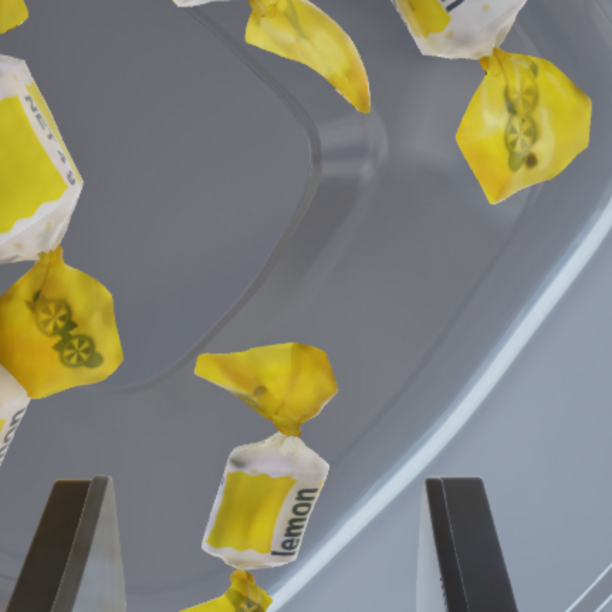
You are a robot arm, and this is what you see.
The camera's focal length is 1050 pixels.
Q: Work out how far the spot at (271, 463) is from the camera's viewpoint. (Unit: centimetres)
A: 15.1 cm.
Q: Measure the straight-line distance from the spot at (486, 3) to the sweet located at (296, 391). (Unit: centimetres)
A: 5.7 cm.
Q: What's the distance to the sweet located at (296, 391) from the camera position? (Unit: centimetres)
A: 14.9 cm.
